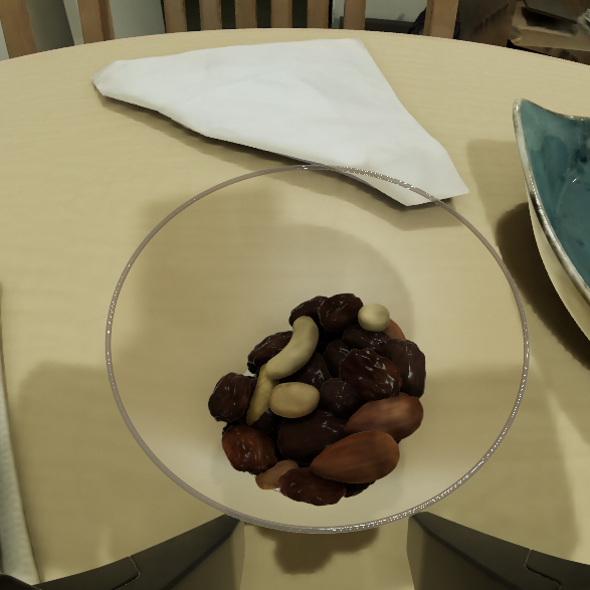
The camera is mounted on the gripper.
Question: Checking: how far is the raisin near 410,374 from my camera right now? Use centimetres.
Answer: about 11.9 centimetres

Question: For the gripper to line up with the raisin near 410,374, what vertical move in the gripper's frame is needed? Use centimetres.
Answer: up by 3.3 centimetres

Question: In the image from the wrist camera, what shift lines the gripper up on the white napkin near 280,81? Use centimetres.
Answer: left by 2.2 centimetres / up by 19.3 centimetres

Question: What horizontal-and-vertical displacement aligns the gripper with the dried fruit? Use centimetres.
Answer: right by 1.2 centimetres / up by 3.3 centimetres

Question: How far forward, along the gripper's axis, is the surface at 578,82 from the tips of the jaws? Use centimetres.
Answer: about 20.9 centimetres

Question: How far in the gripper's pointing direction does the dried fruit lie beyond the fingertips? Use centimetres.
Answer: about 2.9 centimetres

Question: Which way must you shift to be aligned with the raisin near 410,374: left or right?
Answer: right

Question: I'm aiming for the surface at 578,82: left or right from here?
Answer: right

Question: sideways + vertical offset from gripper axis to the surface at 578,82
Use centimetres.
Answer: right by 22.5 centimetres / up by 24.2 centimetres

